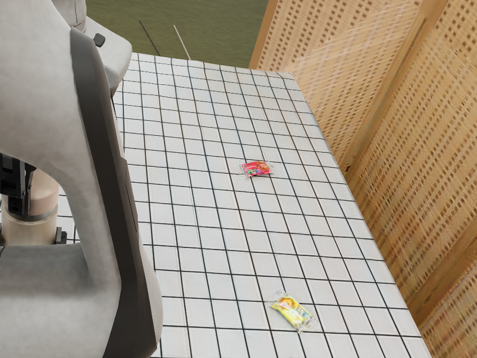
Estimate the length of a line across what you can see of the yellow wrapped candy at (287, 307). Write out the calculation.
Real size: about 6.4 cm
Endpoints: (275, 296), (309, 327)
Size in pixels = sqrt((309 - 275)^2 + (327 - 296)^2) = 46 px
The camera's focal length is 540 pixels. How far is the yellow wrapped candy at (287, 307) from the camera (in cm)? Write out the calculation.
Depth = focal length * real size / size in pixels = 540 * 6.4 / 46 = 75.1 cm
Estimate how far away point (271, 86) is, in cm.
126.2
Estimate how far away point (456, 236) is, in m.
1.11
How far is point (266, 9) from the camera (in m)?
1.69
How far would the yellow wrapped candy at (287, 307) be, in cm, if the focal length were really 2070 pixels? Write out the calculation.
Depth = focal length * real size / size in pixels = 2070 * 6.4 / 46 = 288.0 cm
